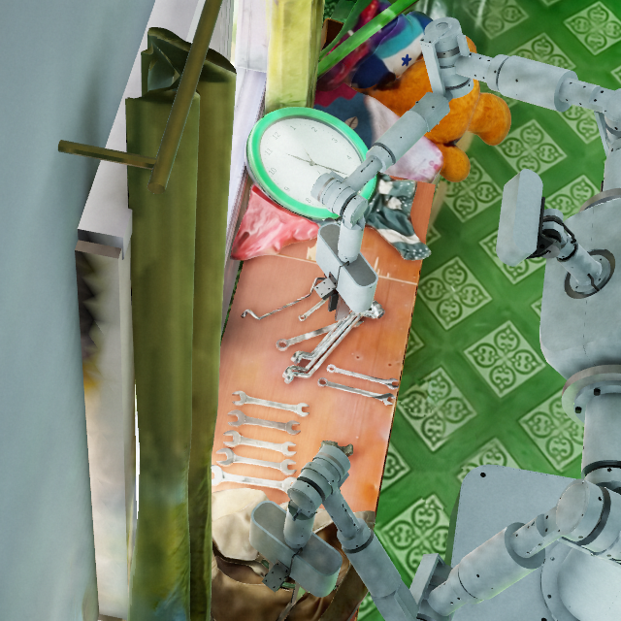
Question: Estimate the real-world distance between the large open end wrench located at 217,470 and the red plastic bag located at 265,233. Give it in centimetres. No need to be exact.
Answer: 52 centimeters.

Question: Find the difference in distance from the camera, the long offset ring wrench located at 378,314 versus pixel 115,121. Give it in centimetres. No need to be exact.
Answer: 118 centimeters.

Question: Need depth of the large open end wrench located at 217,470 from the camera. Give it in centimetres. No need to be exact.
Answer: 265 centimeters.

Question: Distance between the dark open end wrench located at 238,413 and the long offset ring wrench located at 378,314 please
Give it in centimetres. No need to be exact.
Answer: 35 centimeters.

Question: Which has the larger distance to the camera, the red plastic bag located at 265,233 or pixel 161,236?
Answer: The red plastic bag located at 265,233.

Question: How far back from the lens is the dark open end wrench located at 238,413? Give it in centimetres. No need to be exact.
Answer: 272 centimeters.

